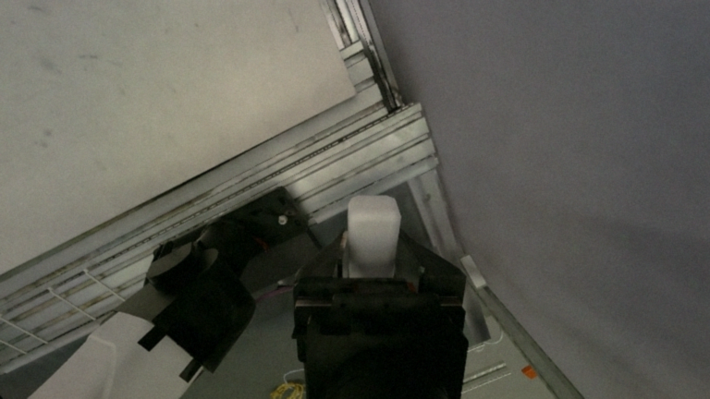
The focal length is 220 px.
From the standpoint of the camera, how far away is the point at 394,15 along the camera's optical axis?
0.232m

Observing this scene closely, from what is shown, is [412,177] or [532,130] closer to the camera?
[532,130]

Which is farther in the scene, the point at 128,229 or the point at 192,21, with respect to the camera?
the point at 128,229

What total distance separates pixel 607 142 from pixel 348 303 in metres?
0.136

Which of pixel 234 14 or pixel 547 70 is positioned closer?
pixel 547 70

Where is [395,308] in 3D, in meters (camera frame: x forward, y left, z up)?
(0.100, -0.019, -0.050)

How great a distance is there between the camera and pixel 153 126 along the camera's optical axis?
24.8 centimetres

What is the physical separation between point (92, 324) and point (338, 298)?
514 mm

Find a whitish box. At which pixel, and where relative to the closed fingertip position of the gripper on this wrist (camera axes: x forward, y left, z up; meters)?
(365, 215), offset (-0.040, 0.007, 0.027)

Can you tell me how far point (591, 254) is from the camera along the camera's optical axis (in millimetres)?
131

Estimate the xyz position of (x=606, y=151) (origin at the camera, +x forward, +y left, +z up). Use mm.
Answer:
(98, -114, 22)

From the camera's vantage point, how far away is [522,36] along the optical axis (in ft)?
0.362

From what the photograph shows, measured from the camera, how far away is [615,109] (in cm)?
8.8

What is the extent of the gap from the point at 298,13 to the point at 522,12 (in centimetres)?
20.8

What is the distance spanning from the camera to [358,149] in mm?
293

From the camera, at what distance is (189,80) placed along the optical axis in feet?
0.768

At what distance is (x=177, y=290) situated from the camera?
0.522 feet

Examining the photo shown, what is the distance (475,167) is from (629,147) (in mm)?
127
